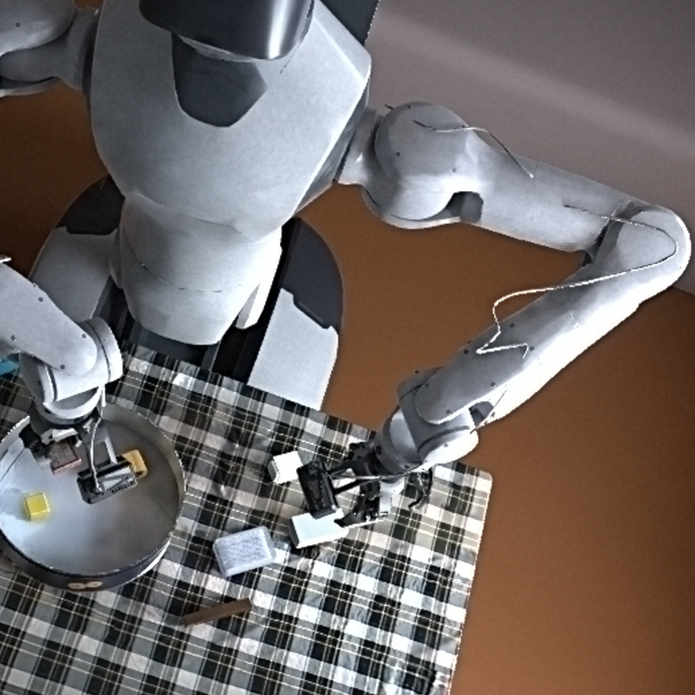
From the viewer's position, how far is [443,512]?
184.3cm

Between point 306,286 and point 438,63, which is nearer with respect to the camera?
point 306,286

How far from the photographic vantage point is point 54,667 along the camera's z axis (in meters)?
1.583

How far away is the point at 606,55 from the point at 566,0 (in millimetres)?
167

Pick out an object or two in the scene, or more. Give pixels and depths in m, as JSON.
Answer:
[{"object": "translucent ribbed box", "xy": [230, 559], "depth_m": 1.696}]

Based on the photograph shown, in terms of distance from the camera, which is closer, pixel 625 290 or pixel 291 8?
pixel 291 8

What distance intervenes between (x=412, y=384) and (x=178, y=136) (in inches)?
15.67

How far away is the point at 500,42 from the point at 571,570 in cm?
116.0

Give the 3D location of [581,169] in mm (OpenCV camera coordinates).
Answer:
(534, -407, 2894)

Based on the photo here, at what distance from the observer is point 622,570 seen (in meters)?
2.753

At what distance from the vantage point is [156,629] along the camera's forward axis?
164.3 cm

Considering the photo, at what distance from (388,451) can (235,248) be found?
0.340 m

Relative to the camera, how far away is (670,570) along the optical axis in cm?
278.4

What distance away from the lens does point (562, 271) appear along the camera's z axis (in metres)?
3.119

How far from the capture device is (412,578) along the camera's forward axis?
69.99 inches

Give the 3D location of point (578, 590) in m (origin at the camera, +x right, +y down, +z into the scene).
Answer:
(0.502, 0.529, 2.699)

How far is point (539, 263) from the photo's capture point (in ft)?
10.213

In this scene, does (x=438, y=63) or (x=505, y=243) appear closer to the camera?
(x=438, y=63)
